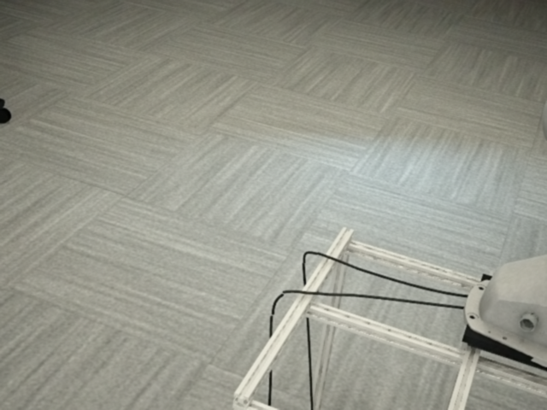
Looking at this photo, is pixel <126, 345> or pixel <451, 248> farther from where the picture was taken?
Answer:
Pixel <451, 248>.
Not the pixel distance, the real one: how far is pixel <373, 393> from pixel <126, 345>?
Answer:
0.64 meters.
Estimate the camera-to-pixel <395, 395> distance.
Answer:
2.03 meters.
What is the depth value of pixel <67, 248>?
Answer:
2.42 meters.
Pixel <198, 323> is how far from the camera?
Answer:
2.18 meters.
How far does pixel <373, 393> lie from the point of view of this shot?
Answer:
2.02 meters.
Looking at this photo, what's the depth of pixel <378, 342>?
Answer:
2.19 meters.
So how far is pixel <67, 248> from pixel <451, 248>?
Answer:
1.23 meters.
